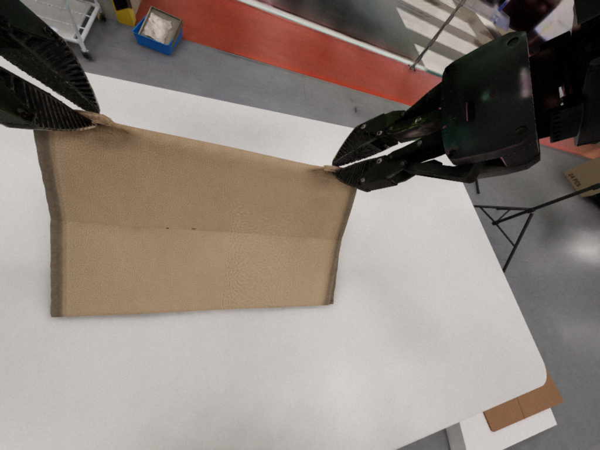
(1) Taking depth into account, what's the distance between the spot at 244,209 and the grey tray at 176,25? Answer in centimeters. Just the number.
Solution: 195
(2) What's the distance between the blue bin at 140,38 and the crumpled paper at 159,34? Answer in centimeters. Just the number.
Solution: 12
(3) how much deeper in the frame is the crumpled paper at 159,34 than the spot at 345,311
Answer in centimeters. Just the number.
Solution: 108
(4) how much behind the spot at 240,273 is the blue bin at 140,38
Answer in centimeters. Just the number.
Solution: 112
